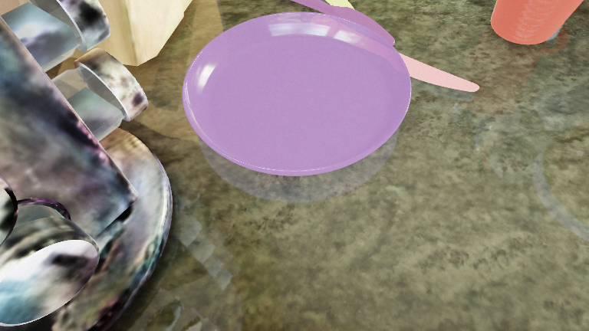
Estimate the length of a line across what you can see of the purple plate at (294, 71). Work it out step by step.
Physical size: about 18.8 cm
Edge pixels: (182, 93), (410, 93)
Size in pixels = 410 - 182 = 228 px
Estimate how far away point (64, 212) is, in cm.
17.5
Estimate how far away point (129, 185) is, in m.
0.213
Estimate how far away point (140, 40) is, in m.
0.303
